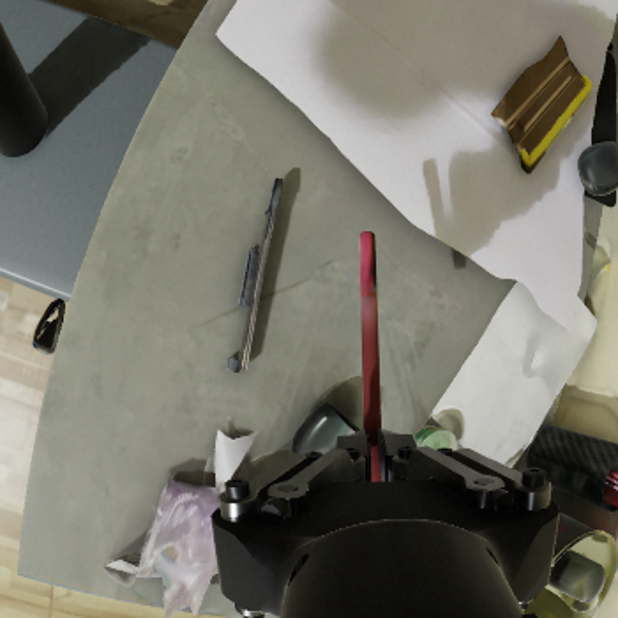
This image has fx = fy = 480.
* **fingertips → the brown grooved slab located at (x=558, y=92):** 44 cm
